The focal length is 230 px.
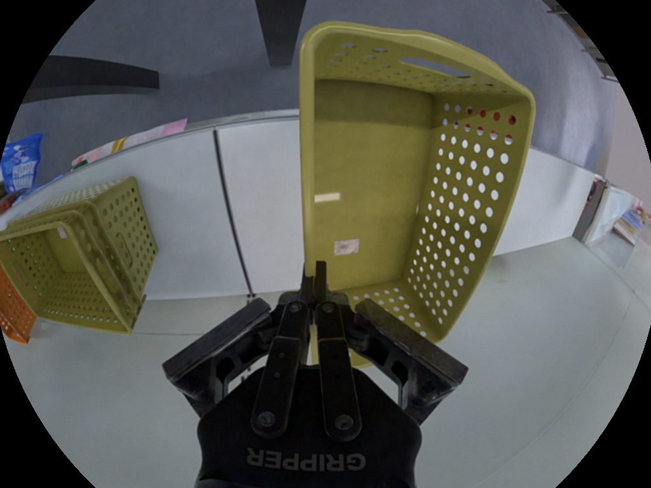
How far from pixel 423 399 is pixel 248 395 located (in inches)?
2.58

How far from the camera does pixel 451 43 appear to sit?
70mm

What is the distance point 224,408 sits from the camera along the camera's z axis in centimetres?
6.5

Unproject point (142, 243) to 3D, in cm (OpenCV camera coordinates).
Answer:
(-26.2, -0.1, 25.8)

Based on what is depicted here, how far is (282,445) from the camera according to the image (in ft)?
0.181

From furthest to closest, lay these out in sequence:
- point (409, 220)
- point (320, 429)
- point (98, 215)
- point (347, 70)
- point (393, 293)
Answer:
point (393, 293) → point (409, 220) → point (98, 215) → point (347, 70) → point (320, 429)

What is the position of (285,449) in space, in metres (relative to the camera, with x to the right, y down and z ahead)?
(-0.013, 0.068, 0.054)

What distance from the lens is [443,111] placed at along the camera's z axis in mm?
183

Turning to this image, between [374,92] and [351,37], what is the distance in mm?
124

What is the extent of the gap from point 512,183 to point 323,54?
0.160m

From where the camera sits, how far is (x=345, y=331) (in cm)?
10.5

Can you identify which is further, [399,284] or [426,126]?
[399,284]

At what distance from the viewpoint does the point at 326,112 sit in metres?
0.182

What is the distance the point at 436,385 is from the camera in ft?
0.231

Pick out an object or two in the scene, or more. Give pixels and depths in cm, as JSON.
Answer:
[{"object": "green basket", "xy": [102, 192], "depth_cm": 17.4}, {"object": "olive-yellow basket", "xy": [376, 223], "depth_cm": 26.2}]

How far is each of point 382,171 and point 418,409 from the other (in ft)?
0.693

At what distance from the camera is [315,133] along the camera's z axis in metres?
0.191

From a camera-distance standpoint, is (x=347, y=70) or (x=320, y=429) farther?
(x=347, y=70)
